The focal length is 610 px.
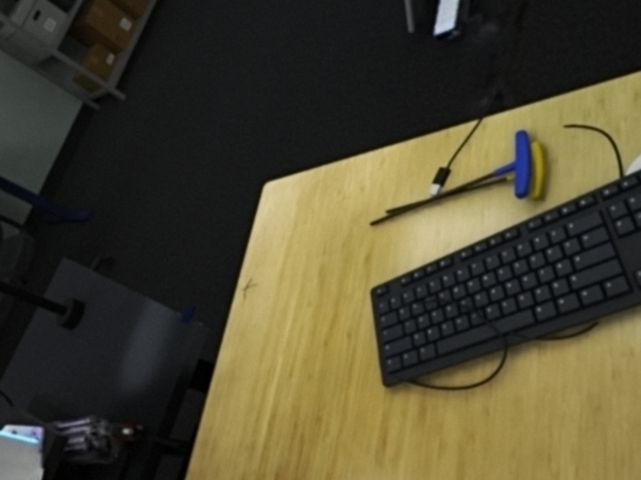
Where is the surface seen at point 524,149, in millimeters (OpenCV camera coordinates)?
(242, -108, 730)

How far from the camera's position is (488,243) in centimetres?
70.3

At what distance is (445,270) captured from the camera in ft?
2.389

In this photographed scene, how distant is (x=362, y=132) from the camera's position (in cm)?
214.8

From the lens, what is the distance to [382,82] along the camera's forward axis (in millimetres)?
2196

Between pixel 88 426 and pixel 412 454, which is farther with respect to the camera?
pixel 88 426

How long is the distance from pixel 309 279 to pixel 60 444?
1.620ft

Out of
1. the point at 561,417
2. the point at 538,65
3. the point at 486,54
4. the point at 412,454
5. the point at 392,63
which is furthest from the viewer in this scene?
the point at 392,63

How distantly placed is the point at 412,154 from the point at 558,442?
0.445m

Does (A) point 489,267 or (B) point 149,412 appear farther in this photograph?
(B) point 149,412

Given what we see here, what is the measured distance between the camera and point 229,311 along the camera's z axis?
2219mm

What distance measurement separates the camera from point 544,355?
62.8cm

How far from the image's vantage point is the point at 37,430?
3.310 ft

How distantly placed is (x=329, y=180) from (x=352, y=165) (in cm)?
4.8

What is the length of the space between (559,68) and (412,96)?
0.501 metres

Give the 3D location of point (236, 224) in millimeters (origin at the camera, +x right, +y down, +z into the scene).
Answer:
(-336, -61, 2435)

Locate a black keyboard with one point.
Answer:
(620, 259)

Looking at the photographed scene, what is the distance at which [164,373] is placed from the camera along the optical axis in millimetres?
1026
